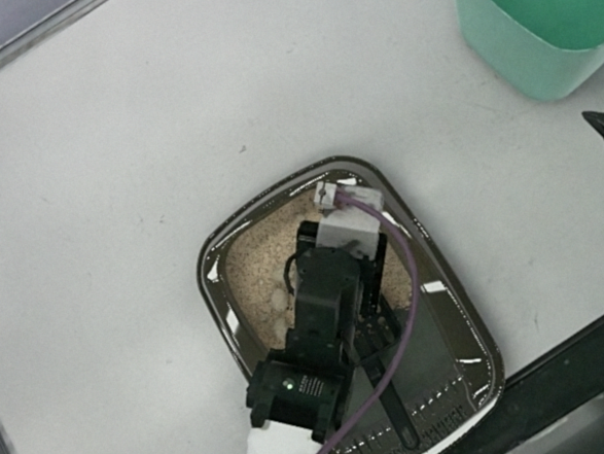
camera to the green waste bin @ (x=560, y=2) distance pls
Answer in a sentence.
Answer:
The z-distance from the camera to the green waste bin @ (x=560, y=2) is 1.000 m.
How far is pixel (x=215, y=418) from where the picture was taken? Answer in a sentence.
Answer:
The camera sees pixel (x=215, y=418) at a depth of 1.034 m.
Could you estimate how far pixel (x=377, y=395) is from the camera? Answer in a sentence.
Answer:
From the lens, pixel (x=377, y=395) is about 0.717 m away.
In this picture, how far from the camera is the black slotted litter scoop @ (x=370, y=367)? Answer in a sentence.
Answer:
The distance from the camera to the black slotted litter scoop @ (x=370, y=367) is 0.943 m.
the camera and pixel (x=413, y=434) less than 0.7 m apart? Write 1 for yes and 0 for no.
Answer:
0
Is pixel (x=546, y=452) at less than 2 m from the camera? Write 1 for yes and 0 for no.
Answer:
1
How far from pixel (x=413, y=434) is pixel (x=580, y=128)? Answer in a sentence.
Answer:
The distance from pixel (x=580, y=128) to pixel (x=413, y=434) is 0.421 m.
